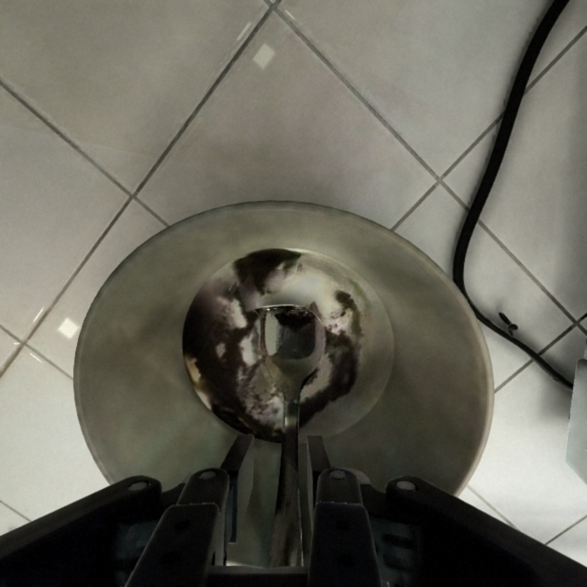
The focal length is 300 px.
**You're trying to reach pixel x=585, y=497. Move left or right?**
right

**From the camera, how far is the spoon seen at x=283, y=358? I need it in inches. No need to be exact.**
6 inches

**how far to strafe and how far to raise or lower to aim at pixel x=528, y=410
I need it in inches. No need to be exact.**
right: 6 inches and up: 0 inches

**Is the gripper's aim off the spoon seen at x=283, y=358 by no more than 0.74 inches? Answer yes or no.**
no

**Is pixel x=264, y=523 at a distance of less than 2 inches from the tips of the gripper fingers? Answer yes or no.**
yes

**Am I supposed to move up or down in my camera frame to point at pixel x=585, y=497?**
down

